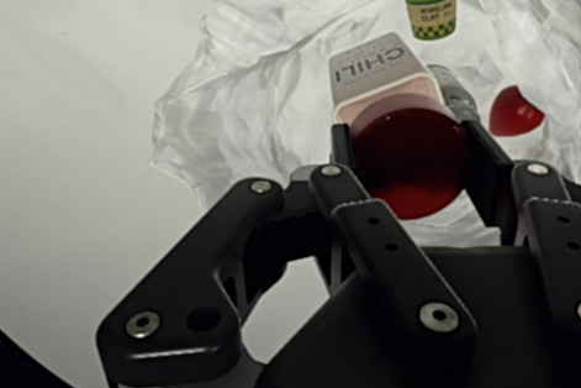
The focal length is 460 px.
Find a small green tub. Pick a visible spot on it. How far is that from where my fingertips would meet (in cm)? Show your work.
Where the fingertips would meet: at (402, 143), depth ≈ 17.1 cm
Small green tub: at (437, 19), depth ≈ 34.2 cm
Ahead = object depth - fingertip depth = 34.2 - 17.1 = 17.1 cm
Right of the fingertips ≈ 5.8 cm
Down from the fingertips ≈ -9.4 cm
Straight-line distance = √(ahead² + right² + down²) = √(17.1² + 5.8² + (-9.4)²) = 20.4 cm
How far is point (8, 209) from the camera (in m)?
0.473
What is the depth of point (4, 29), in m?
0.390
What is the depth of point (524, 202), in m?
0.110
